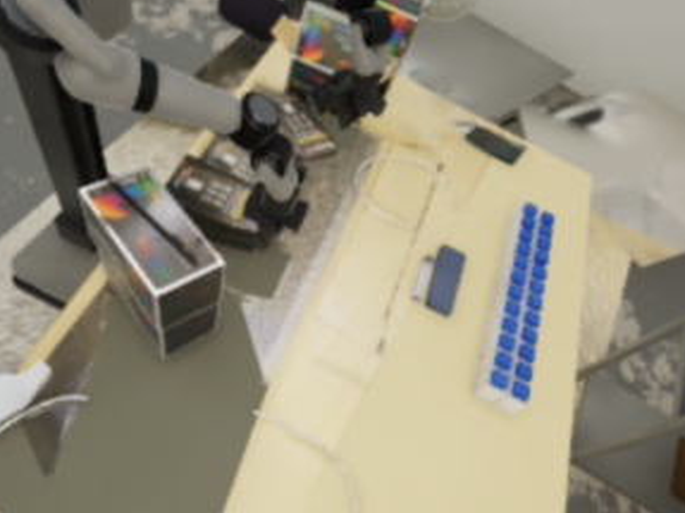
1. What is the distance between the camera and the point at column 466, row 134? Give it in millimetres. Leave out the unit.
1270
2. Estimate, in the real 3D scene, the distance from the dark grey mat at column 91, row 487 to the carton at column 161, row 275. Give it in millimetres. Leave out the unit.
314
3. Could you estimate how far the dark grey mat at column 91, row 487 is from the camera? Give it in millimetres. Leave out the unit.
601
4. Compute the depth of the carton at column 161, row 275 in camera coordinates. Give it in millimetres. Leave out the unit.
591
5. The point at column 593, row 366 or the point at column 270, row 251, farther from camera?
point at column 593, row 366
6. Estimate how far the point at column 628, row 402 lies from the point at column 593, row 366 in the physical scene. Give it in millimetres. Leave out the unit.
191
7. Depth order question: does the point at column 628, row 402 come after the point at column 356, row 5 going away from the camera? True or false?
True.
